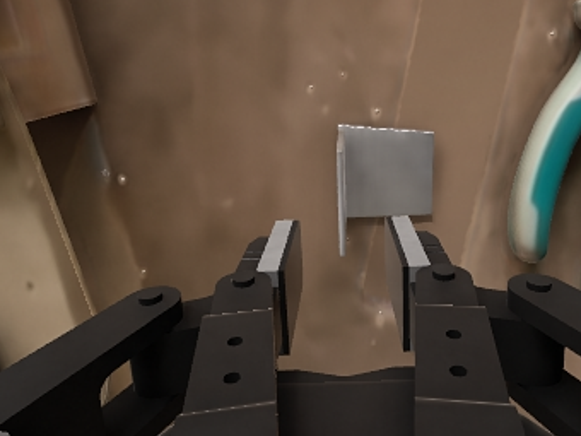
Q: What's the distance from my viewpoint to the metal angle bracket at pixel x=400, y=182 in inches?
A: About 8 inches.
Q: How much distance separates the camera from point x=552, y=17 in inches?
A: Around 7 inches.
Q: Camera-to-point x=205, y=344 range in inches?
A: I'd say 3 inches.
